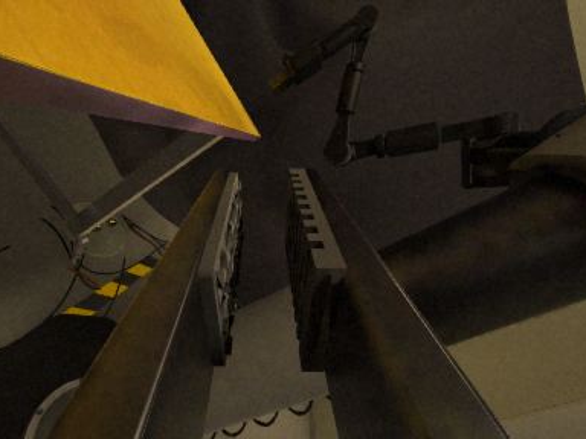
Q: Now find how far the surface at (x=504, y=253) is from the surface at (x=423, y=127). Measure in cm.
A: 52.2
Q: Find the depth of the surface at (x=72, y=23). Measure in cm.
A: 13.7
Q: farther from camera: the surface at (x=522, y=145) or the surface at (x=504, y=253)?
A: surface at (x=522, y=145)
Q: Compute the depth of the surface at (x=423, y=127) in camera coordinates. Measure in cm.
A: 75.3
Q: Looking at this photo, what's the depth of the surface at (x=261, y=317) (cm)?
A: 40.5
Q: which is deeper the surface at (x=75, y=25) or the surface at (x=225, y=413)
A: surface at (x=225, y=413)
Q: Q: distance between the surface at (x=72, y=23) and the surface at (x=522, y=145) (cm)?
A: 77.0
